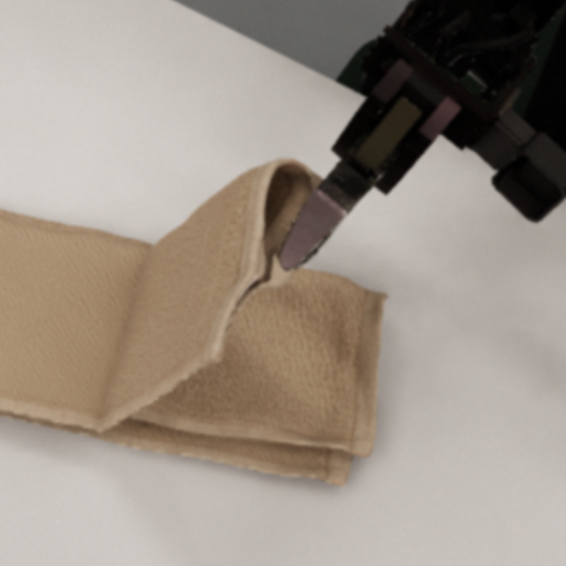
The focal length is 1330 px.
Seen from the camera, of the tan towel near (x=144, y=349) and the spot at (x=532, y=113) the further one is the spot at (x=532, y=113).
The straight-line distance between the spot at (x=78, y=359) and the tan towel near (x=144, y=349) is 3 in.
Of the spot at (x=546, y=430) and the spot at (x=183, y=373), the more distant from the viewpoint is the spot at (x=546, y=430).
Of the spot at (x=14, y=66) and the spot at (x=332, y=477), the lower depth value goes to the spot at (x=332, y=477).
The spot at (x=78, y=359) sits 40 in from the camera.
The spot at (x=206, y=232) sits 38 in from the camera.
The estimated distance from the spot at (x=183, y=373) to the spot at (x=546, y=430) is 13 in.
